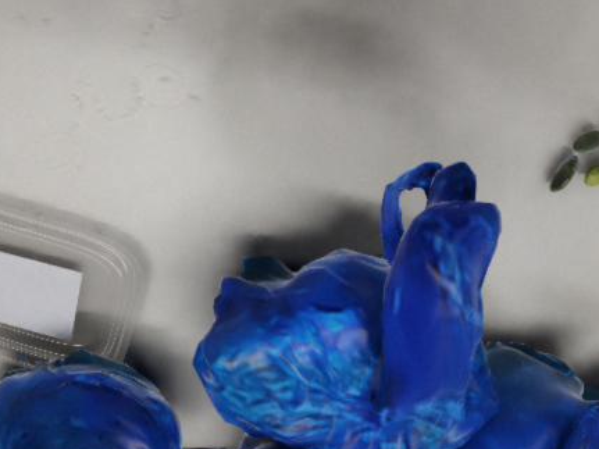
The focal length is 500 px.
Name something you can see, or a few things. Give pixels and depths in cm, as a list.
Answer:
- blue bag [388,346]: 19.9 cm

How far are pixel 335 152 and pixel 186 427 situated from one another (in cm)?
23.9

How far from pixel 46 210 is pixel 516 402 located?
0.330 metres

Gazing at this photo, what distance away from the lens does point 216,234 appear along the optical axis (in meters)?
0.304

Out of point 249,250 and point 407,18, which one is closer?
point 407,18

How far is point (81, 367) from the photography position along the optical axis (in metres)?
0.286

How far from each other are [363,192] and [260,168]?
65mm

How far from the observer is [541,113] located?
11.91 inches

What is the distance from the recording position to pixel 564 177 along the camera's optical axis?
300 millimetres

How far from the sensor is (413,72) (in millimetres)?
282

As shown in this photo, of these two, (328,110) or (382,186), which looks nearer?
(328,110)

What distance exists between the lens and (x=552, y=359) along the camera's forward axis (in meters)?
0.364

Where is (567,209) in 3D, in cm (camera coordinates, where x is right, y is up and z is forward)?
(19.6, 1.6, 33.4)

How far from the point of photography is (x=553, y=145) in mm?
313

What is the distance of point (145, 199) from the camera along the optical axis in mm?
288

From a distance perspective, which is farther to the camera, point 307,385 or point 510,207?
point 510,207

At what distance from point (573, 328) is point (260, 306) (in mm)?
289

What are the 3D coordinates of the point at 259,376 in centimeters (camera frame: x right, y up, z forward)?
(-1.9, -7.6, 24.6)
